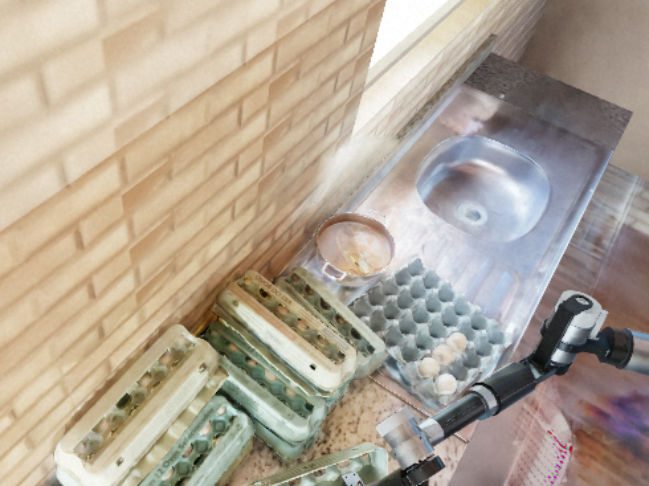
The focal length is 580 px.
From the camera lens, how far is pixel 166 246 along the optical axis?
864 millimetres

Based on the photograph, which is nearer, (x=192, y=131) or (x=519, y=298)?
(x=192, y=131)

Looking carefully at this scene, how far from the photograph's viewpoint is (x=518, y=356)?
257.3 centimetres

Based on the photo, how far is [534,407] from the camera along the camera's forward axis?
7.946 feet

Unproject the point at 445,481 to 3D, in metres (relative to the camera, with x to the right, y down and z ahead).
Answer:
(0.238, 0.473, 1.191)

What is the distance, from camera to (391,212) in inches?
64.94

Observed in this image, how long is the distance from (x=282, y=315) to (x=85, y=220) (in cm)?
54.2

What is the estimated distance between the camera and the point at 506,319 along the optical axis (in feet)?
4.839

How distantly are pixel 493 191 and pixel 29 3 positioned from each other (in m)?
1.707

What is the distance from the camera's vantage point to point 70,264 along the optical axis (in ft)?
2.212

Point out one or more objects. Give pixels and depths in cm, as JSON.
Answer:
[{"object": "beige egg carton", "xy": [296, 355], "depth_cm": 107.6}, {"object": "gray egg tray", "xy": [395, 302], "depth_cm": 139.1}]

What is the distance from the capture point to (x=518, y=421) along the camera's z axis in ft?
7.762

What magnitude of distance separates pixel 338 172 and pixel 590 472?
1.634 metres

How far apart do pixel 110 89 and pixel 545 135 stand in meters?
1.702

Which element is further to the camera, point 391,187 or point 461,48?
point 461,48

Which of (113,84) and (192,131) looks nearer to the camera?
(113,84)

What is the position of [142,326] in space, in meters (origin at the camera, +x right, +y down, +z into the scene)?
(-0.299, 0.137, 0.932)

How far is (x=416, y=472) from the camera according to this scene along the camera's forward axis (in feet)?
2.519
